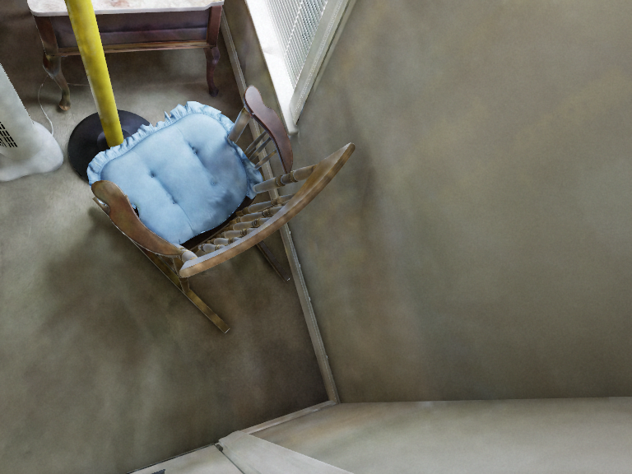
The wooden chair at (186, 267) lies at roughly 3.3 feet from the camera.
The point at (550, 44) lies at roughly 2.1 feet from the camera.
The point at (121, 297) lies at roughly 5.8 feet from the camera.
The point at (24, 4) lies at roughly 6.7 feet from the camera.
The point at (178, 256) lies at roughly 4.2 feet from the camera.
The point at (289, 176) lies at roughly 4.5 feet from the camera.
